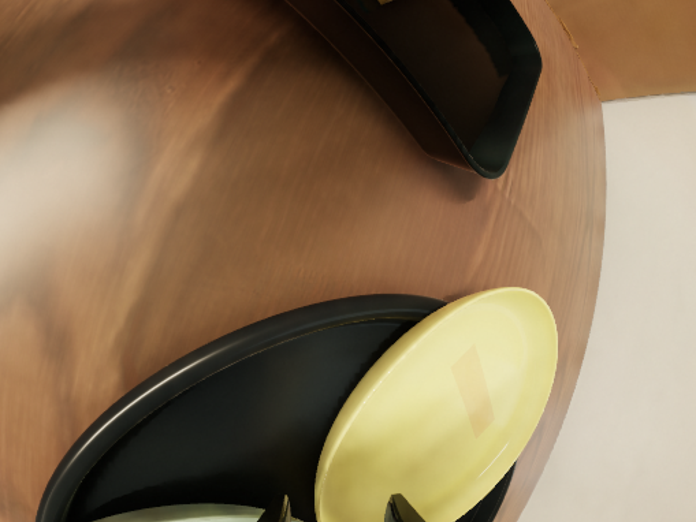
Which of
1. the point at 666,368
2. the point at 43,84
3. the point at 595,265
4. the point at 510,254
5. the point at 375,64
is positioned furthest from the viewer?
the point at 595,265

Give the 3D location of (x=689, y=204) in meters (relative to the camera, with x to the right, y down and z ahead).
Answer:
(0.526, -0.093, 0.310)

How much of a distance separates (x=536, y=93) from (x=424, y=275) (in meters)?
0.263

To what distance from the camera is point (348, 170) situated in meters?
0.156

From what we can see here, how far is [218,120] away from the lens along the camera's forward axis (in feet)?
0.395

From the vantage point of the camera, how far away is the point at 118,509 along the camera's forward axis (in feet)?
0.300

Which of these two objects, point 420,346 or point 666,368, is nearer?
point 420,346

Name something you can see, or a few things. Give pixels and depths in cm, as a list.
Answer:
- rectangular black tray [425,43]: 16.6 cm
- yellow plate [469,366]: 17.1 cm

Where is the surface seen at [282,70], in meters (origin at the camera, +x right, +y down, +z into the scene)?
(-0.029, -0.089, 0.135)

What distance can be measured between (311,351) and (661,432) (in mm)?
477

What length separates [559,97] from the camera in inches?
12.86

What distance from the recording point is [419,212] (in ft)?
0.597

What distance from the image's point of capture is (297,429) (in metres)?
0.141

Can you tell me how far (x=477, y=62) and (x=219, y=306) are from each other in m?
0.228

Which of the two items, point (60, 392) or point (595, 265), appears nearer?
point (60, 392)

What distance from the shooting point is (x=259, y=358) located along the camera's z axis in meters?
0.130

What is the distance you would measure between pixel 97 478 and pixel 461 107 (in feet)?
0.891

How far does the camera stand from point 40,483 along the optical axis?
74 mm
